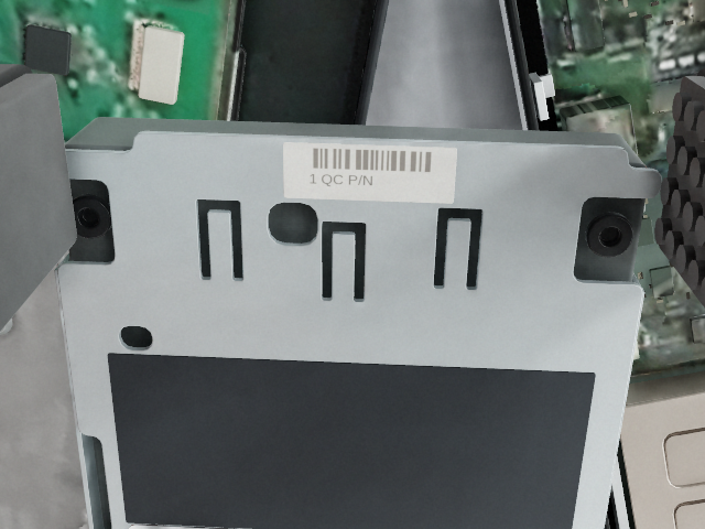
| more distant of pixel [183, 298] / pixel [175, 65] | Pixel [175, 65] |
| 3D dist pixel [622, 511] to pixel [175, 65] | 16.0 cm |
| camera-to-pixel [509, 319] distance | 10.9 cm |
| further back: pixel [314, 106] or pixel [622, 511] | Pixel [622, 511] |
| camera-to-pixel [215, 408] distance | 11.7 cm |
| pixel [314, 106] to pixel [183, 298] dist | 6.2 cm |
